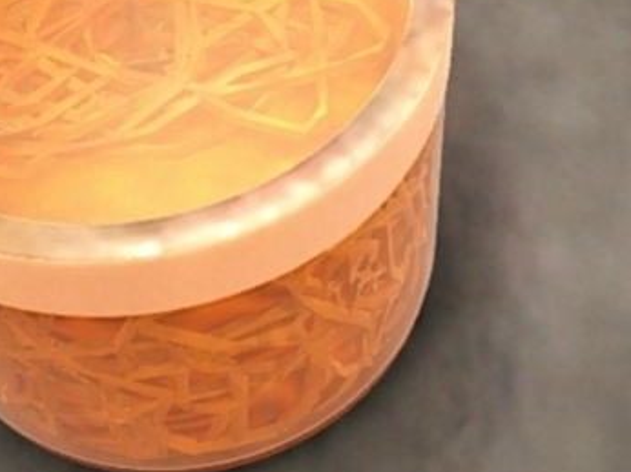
**Less than 6 in from the camera: is that where the spot at pixel x=493, y=296 is? (yes/no)**
No

**Of the spot at pixel x=551, y=465 and the spot at pixel x=549, y=31, which one is farther from the camera?**
The spot at pixel x=549, y=31

**Answer this for the image: the spot at pixel x=130, y=294 closer to the camera than the spot at pixel x=444, y=407? (yes/no)**
Yes

